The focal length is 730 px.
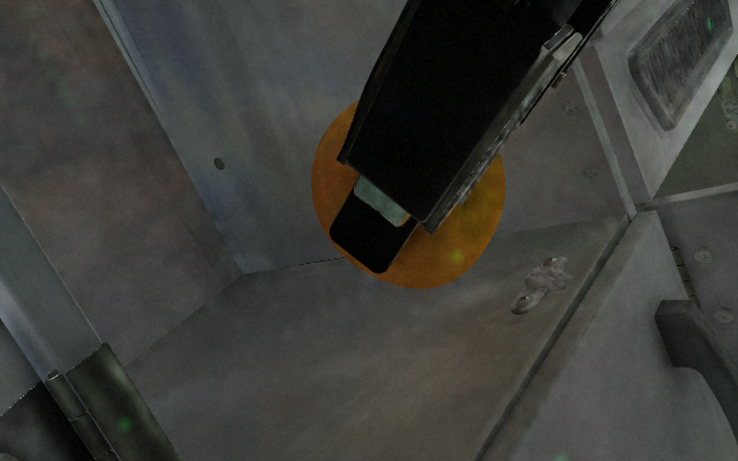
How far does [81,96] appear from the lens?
445 mm

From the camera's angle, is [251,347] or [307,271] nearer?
[251,347]

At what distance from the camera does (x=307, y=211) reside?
0.45 meters

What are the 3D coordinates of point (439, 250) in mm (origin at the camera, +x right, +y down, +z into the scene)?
(21, 6, 219)

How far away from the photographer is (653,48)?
352 millimetres

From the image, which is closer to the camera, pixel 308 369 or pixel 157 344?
pixel 308 369

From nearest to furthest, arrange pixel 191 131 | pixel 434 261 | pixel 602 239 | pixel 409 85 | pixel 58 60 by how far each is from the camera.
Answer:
pixel 409 85
pixel 434 261
pixel 602 239
pixel 58 60
pixel 191 131

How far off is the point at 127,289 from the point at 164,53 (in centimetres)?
14.6

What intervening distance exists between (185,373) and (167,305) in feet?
0.30

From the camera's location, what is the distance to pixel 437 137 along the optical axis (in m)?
0.16

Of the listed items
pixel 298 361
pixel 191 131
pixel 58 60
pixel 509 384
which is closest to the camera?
pixel 509 384

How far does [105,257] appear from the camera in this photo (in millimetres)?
441

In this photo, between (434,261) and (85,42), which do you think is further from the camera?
(85,42)

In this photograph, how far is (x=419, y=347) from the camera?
0.30 meters

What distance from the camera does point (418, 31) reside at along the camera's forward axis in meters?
0.14

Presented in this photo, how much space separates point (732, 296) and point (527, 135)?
11.9cm

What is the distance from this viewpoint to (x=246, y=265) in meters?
0.51

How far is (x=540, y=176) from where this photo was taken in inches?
13.55

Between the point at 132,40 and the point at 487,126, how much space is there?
368 mm

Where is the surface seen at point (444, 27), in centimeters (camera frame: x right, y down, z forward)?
(1.4, -3.9, 14.0)

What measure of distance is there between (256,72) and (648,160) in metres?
0.21

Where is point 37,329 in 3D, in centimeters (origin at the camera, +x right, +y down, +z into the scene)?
(-5.9, 1.7, 13.0)

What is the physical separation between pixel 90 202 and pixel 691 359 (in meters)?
0.34
